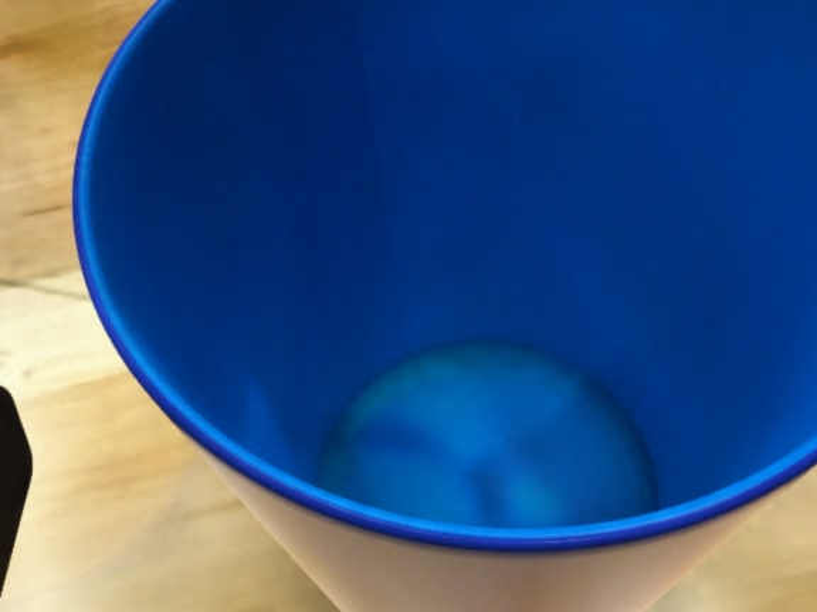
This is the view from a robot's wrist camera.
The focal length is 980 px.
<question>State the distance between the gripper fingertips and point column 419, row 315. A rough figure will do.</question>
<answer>About 9 centimetres.</answer>
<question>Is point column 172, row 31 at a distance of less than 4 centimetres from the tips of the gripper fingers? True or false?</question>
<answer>False.</answer>
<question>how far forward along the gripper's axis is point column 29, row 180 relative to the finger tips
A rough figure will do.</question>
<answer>About 13 centimetres.</answer>
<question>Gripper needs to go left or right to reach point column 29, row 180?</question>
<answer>Left.</answer>
